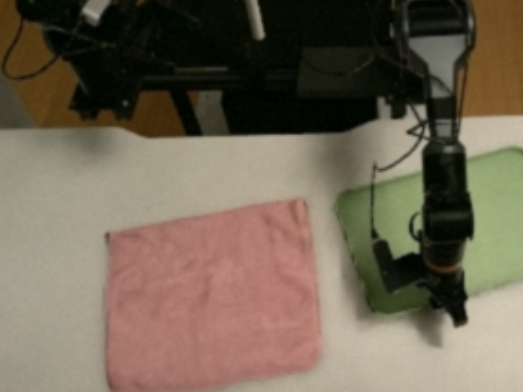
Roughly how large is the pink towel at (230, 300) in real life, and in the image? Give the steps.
True span ≈ 34.4 cm
Edges: (106, 324), (318, 284)
Span in the image = √((318 − 106)² + (324 − 284)²) = 216 px
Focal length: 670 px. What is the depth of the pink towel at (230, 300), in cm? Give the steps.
Depth = focal length × true span / span in the image = 670 × 34.4 / 216 = 106.7 cm
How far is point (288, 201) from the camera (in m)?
1.190
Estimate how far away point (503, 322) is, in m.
1.053
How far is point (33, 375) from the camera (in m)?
1.052
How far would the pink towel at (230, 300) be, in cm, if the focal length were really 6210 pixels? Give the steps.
Depth = focal length × true span / span in the image = 6210 × 34.4 / 216 = 989.0 cm
